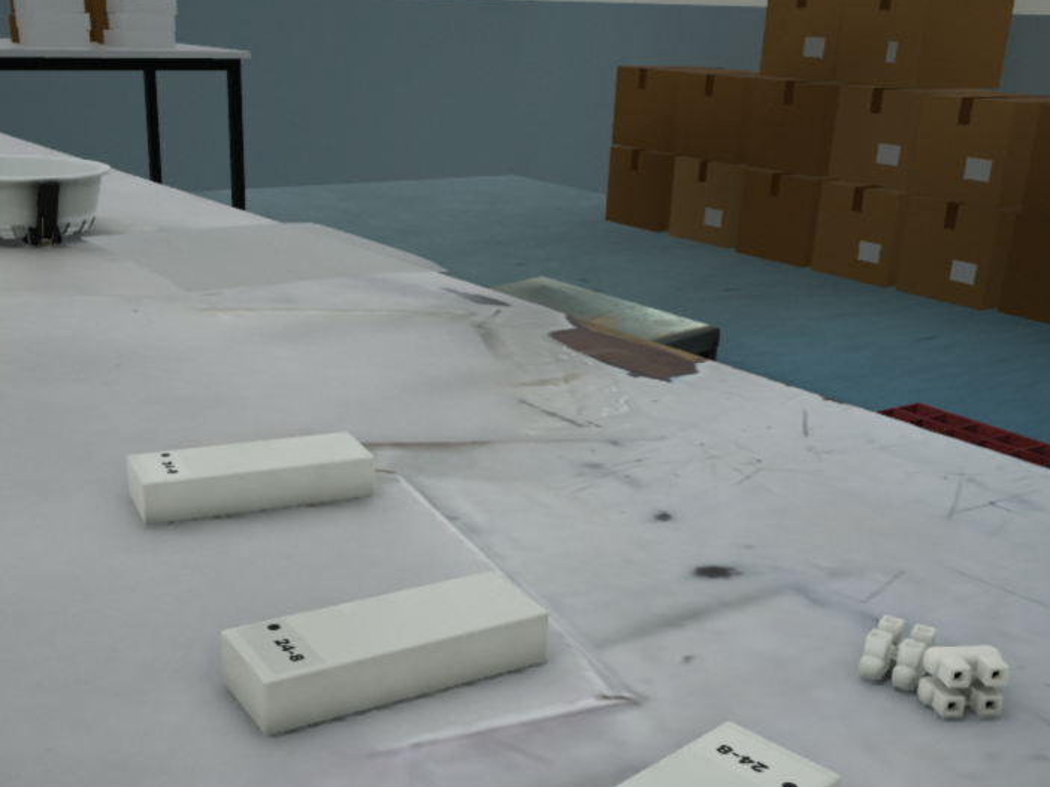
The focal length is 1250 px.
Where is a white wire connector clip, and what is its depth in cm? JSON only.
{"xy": [970, 669], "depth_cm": 36.9}
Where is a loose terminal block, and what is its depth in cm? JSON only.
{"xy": [893, 650], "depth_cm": 40.0}
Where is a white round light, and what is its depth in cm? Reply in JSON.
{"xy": [42, 205], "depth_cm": 99.4}
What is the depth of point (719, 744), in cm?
32.4
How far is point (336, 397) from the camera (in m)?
0.658
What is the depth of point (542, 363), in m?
0.734
